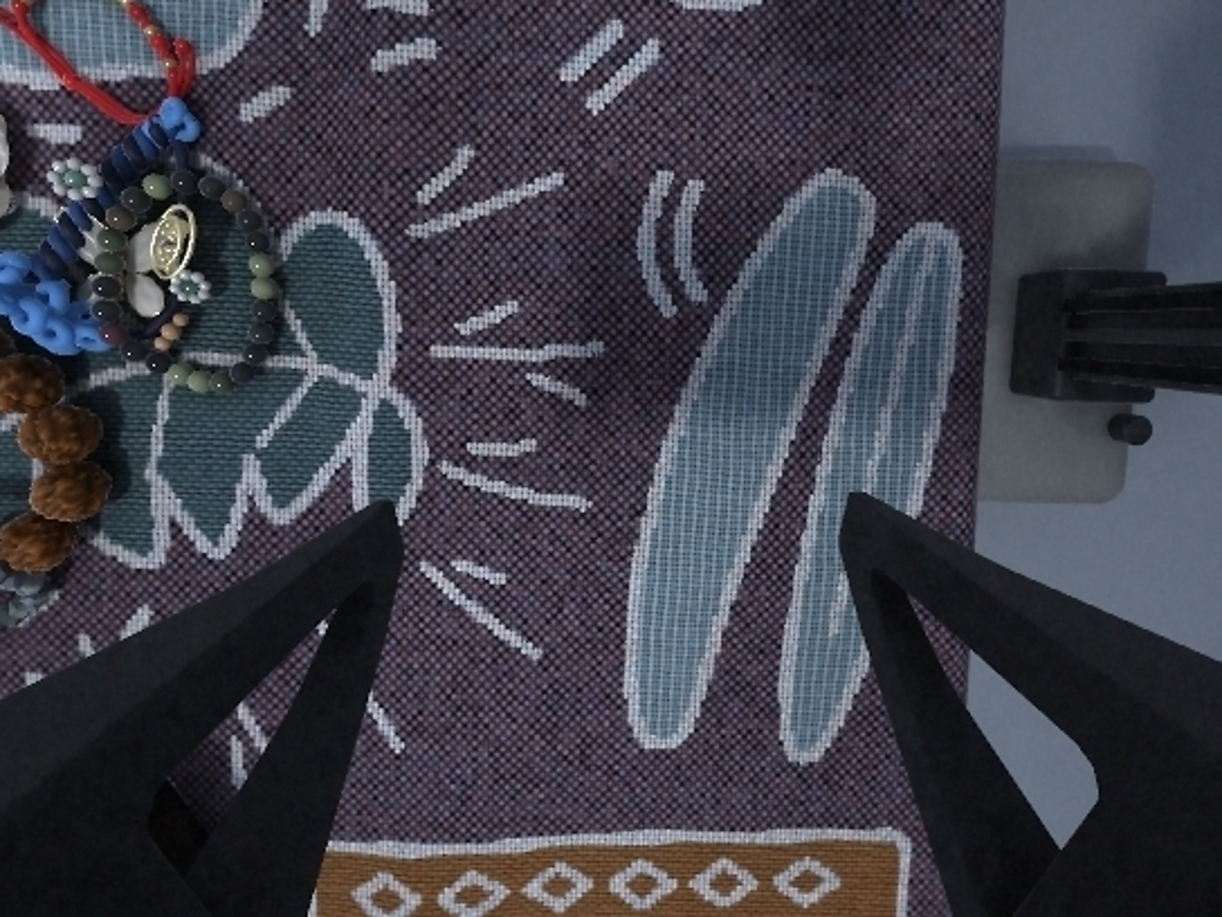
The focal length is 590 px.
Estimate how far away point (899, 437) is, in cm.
22.0
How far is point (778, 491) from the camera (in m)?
0.217
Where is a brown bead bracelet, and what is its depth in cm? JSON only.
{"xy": [59, 493], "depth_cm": 19.3}
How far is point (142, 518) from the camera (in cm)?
21.4
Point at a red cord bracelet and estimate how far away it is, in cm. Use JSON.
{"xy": [126, 1], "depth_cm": 19.4}
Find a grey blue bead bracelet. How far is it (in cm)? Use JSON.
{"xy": [1, 616], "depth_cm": 20.8}
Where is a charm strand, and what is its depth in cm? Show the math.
Location: (169, 261)
Edges: (166, 211), (187, 300)
Size in the image = √((187 − 166)² + (300 − 211)²) = 91 px
Real size ≈ 2.9 cm
Distance = focal length × real size ÷ size in the image = 590 × 2.9 ÷ 91 = 18.8 cm
